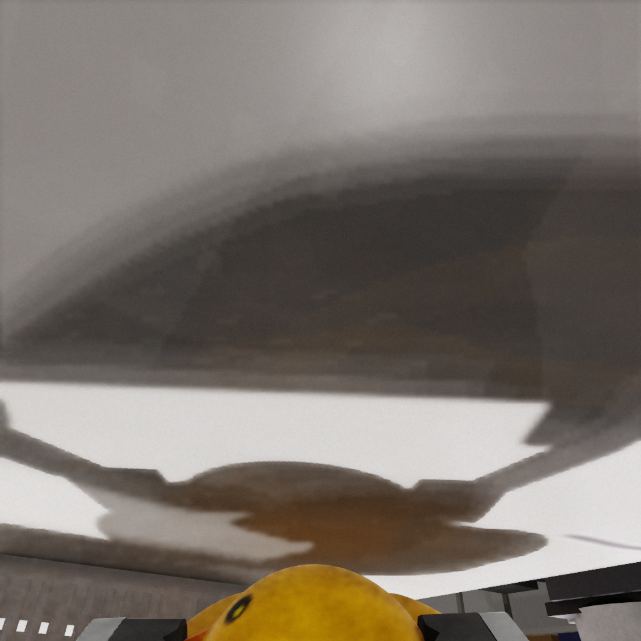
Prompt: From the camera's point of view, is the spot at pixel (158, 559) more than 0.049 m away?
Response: Yes.

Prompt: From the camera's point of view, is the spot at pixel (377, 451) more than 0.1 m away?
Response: No.

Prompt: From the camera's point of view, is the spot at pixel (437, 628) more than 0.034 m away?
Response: Yes.

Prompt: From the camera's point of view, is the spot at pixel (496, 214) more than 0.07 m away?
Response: No.

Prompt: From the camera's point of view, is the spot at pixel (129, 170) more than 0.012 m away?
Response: Yes.

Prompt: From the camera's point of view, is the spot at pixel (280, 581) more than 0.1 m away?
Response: No.

